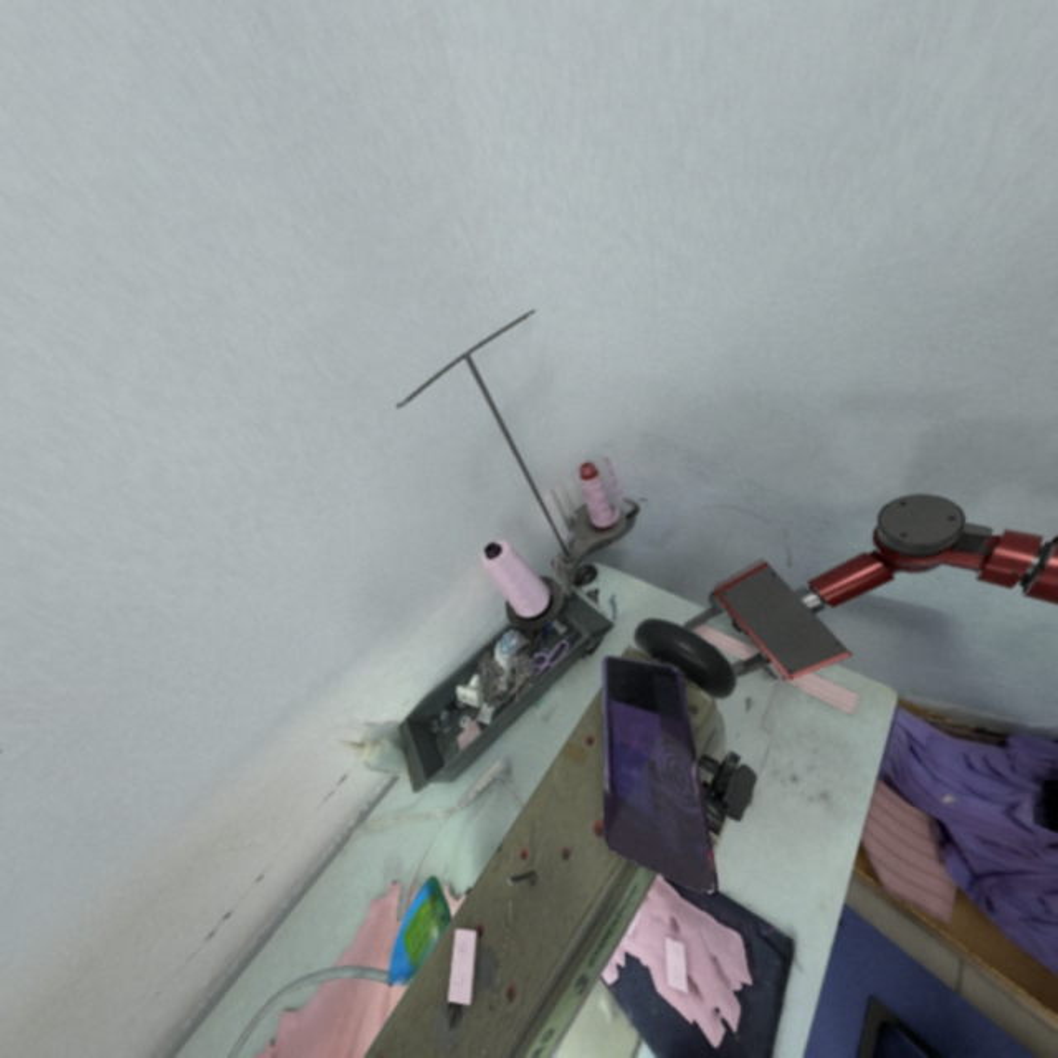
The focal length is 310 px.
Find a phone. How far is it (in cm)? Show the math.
Pixel: (642, 800)
Endpoints: (603, 786), (699, 770)
Size in pixels = sqrt((699 - 603)^2 + (786 - 770)^2) = 97 px
Physical size: about 8.2 cm
Distance = focal length * physical size / size in pixels = 310 * 8.2 / 97 = 26.2 cm
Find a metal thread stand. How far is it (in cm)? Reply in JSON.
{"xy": [594, 538], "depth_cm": 70.3}
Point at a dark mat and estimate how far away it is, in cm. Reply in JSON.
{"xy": [670, 1030], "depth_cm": 33.4}
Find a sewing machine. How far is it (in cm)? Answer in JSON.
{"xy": [548, 982], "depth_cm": 23.5}
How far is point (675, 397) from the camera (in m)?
0.546
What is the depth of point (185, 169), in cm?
28.0
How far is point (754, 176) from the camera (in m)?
0.327
